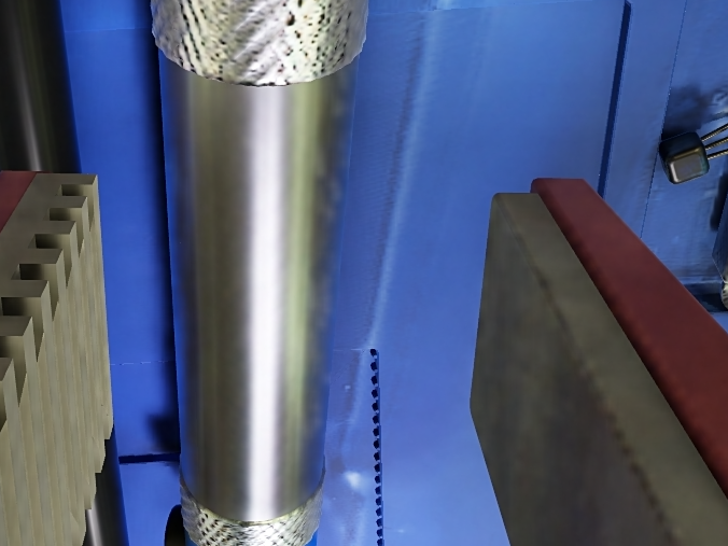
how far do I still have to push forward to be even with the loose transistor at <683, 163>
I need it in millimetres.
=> approx. 40 mm
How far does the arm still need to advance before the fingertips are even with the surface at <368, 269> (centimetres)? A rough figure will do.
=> approx. 5 cm
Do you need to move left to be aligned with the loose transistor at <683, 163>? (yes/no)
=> no
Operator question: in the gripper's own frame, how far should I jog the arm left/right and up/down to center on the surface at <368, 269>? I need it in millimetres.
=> right: 10 mm; down: 21 mm
